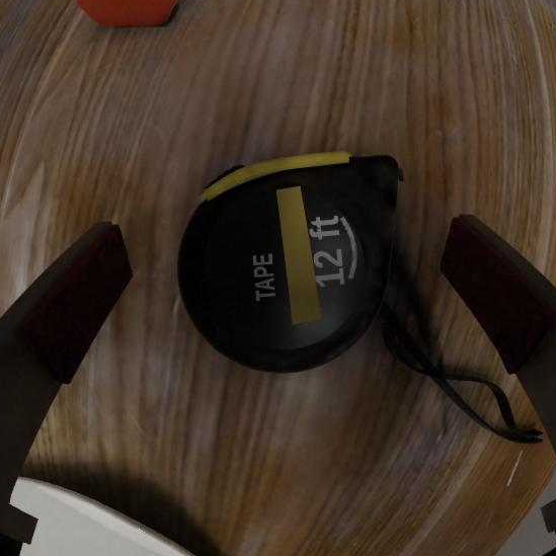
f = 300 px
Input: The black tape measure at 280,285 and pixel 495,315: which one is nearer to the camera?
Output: Pixel 495,315 sits closer.
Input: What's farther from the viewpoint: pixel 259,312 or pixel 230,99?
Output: The farther one is pixel 230,99.
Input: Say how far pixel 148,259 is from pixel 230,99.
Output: roughly 74 millimeters
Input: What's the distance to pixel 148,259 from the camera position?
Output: About 114 millimeters.
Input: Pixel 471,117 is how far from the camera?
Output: Its depth is about 109 millimeters.
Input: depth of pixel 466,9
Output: That's 103 millimeters.
